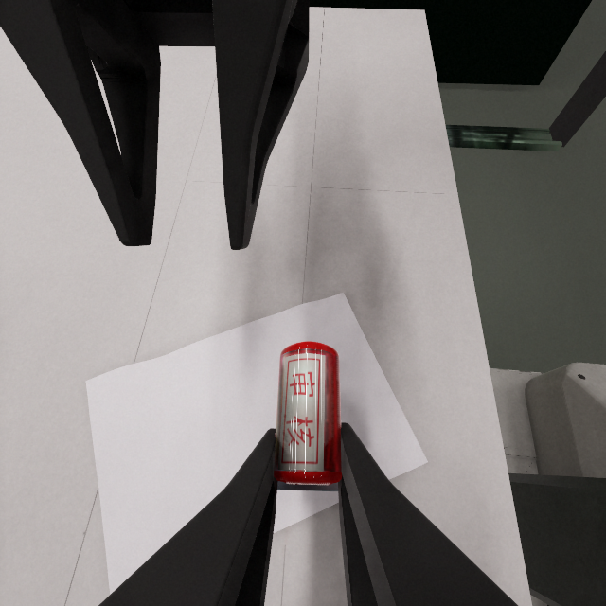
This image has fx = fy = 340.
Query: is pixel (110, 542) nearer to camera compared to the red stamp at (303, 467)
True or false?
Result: false
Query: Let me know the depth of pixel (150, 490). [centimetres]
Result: 16.0 cm
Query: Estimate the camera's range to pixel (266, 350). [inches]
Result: 7.4 in
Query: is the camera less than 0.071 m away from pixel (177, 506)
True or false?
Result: false
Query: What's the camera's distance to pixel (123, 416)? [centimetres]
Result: 17.4 cm
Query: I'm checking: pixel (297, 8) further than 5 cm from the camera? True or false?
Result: true
